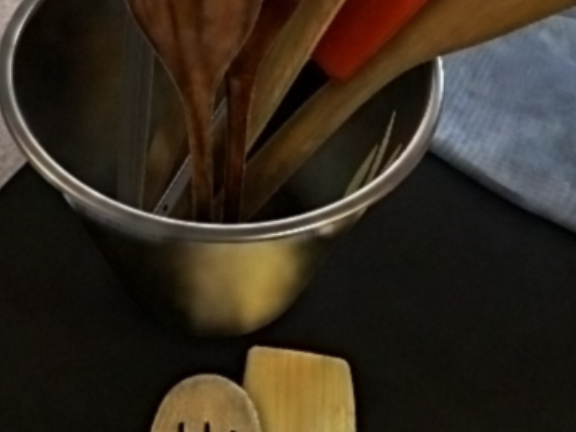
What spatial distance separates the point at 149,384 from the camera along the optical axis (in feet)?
0.761

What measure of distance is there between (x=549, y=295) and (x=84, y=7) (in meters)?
0.309

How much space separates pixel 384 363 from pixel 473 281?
0.082m

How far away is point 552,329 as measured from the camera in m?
0.293

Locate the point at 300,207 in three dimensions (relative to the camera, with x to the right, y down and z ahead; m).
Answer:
(0.004, -0.007, 0.295)

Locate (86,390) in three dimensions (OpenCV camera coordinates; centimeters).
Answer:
(-11.1, 9.4, 22.4)

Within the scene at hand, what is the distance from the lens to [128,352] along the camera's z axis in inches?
9.33

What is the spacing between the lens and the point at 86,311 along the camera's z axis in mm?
242

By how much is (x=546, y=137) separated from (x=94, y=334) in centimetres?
34.1

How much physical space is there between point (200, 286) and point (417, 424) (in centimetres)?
16.2

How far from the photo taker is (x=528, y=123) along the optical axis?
13.94 inches

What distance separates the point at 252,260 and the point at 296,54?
7.2 cm

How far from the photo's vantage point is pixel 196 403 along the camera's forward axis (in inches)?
8.91

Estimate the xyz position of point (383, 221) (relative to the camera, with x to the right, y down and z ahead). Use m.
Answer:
(0.059, 0.003, 0.308)

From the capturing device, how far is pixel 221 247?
0.118 metres

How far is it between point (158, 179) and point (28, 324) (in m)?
0.116

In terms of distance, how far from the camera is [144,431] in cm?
22.2

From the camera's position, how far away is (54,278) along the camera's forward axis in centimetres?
24.7
